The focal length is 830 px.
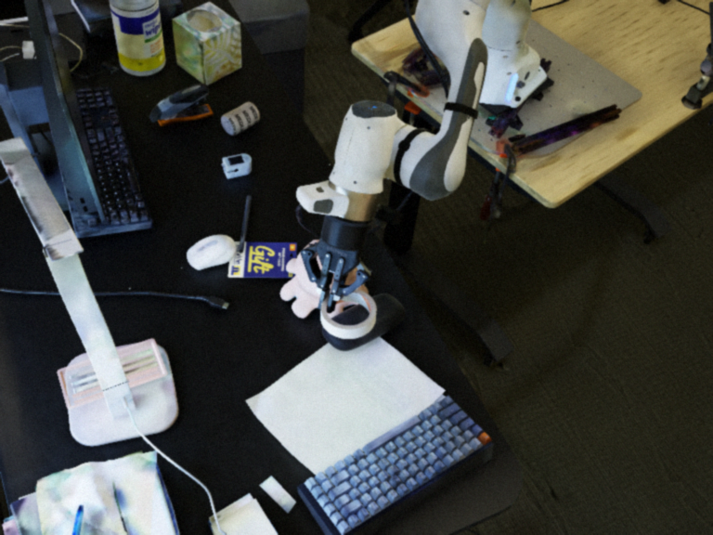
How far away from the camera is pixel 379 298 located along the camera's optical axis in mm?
1566

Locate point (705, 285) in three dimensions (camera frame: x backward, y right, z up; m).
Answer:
(-2.670, 1.120, -0.058)

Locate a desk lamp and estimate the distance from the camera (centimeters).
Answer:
(20, 167), 128.3 centimeters

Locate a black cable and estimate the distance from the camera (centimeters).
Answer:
(216, 303), 157.0 centimeters

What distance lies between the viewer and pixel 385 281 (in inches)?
65.00

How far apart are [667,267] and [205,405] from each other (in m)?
1.806

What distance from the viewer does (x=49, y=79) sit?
1546 millimetres

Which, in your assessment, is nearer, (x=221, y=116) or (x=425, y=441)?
(x=425, y=441)

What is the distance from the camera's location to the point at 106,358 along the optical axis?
1.276 meters

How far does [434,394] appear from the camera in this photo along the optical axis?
1474 millimetres

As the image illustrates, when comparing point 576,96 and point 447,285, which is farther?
point 447,285

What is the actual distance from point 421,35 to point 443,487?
73.2 cm

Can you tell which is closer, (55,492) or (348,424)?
(55,492)

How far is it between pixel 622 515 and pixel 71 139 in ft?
5.344

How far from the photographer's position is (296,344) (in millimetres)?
1542

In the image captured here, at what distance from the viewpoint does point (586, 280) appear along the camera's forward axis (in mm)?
2647

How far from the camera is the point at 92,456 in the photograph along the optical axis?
1.372 meters

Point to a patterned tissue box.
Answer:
(218, 45)

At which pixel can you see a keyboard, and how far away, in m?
[380, 478], 1.346 m

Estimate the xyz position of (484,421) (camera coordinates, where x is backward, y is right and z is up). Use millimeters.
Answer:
(-1469, 226, -272)

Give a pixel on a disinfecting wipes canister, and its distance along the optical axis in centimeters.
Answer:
(142, 61), 195.7 centimeters

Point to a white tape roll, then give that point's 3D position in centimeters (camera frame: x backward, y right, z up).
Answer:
(335, 328), at (-137.4, -3.5, -10.1)

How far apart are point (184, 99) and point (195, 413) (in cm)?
75.6
